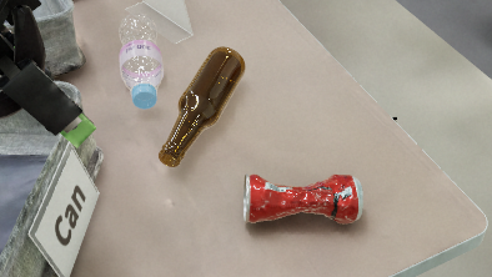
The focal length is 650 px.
Prompt: Before the grasp: does the brown glass bottle near (229, 69) fit within a 0.03 m grip aperture?
Response: No

Prompt: Compute the norm of the vector from the clear plastic bottle near (139, 51) to the brown glass bottle near (229, 69). Answer in a sentence.
Response: As the crow flies, the clear plastic bottle near (139, 51) to the brown glass bottle near (229, 69) is 0.117 m.

Prompt: The clear plastic bottle near (139, 51) and the plastic sign near (156, 0): which is further from the camera? Answer in a sentence.
Response: Depth comparison of the clear plastic bottle near (139, 51) and the plastic sign near (156, 0): the farther is the plastic sign.

